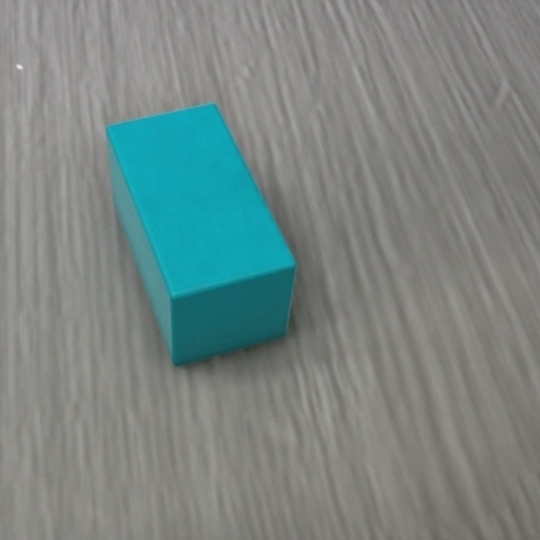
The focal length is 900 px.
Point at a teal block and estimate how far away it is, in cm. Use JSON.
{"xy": [238, 262], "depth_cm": 17.6}
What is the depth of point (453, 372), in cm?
19.2
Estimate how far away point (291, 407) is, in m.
0.19
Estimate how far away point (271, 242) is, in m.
0.18
